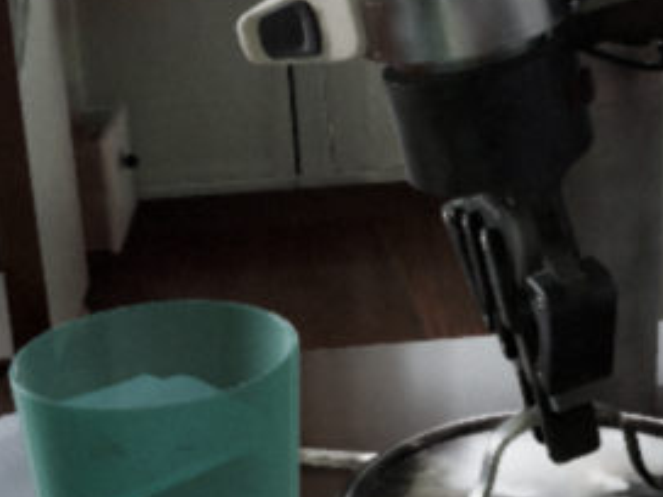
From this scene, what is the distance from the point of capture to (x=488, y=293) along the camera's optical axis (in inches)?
25.88

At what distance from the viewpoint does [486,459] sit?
0.672 meters

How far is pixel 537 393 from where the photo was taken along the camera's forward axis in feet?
2.139

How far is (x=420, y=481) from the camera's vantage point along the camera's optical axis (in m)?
0.716

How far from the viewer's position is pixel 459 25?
57.0cm

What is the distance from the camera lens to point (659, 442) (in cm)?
74.3

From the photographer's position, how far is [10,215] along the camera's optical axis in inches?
40.27

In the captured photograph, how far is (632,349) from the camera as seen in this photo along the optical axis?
0.799 metres

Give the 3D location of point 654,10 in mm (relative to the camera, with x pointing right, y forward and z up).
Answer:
(117, 580, 86)

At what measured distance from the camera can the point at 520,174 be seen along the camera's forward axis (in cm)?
59.6

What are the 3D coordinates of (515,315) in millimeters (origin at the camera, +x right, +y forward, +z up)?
(72, 632, -26)
